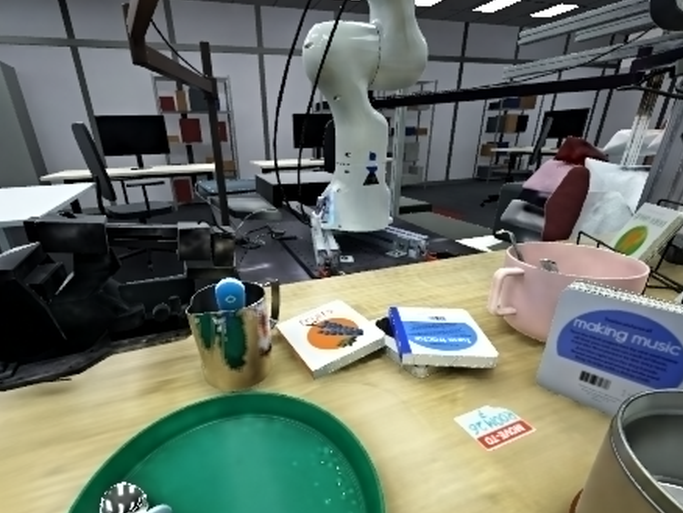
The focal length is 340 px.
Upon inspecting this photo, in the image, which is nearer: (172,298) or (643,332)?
(643,332)

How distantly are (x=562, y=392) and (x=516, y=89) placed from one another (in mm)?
895

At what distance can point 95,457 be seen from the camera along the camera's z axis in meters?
0.226

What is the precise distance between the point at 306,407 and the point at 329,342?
101 millimetres

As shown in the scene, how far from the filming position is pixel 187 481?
0.209 meters

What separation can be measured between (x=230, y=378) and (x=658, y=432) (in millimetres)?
295

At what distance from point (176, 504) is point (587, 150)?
4.524 feet

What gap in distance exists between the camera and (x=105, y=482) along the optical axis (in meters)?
0.194

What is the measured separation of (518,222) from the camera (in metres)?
1.305

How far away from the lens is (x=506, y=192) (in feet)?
5.113

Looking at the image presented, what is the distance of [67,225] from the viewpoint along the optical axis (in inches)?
12.87

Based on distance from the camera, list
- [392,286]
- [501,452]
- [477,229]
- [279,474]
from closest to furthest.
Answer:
[279,474] → [501,452] → [392,286] → [477,229]

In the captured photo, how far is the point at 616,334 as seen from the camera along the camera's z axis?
0.931 ft

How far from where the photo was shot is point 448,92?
3.570 feet

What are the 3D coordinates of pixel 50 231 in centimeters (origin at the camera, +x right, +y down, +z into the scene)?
(-29.7, -2.3, 32.1)

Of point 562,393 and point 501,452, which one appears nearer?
point 501,452

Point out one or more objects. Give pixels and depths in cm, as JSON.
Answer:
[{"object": "white board book", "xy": [339, 343], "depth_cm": 35.3}, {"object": "metal cup", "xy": [233, 368], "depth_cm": 29.4}]

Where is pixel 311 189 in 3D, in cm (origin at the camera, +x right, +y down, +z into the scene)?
(-13.6, -24.9, 137.6)
